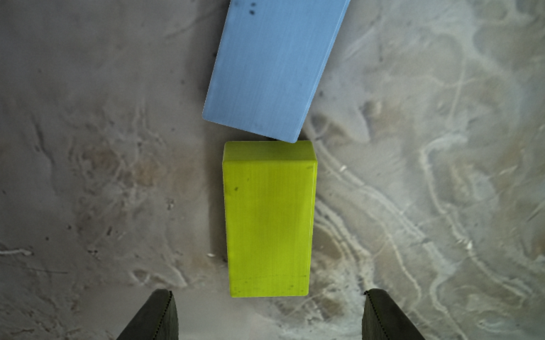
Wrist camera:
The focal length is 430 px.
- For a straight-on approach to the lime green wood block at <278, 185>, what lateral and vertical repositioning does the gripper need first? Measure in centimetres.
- right: 0.1 centimetres and up: 1.7 centimetres
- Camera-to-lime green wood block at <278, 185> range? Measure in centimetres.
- 13.4 centimetres
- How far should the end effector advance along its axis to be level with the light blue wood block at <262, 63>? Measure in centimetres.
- 3.3 centimetres
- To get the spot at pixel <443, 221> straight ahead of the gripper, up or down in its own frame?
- down
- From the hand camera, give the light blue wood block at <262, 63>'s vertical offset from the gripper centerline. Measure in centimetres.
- up: 5.5 centimetres
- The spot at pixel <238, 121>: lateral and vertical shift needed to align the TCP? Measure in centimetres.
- left: 1.0 centimetres and up: 3.9 centimetres
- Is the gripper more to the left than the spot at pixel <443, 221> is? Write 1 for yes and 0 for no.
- 1
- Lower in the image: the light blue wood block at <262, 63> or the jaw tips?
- the jaw tips
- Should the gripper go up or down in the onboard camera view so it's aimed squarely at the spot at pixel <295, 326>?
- down
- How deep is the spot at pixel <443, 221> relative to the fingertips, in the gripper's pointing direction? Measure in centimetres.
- 5.0 centimetres
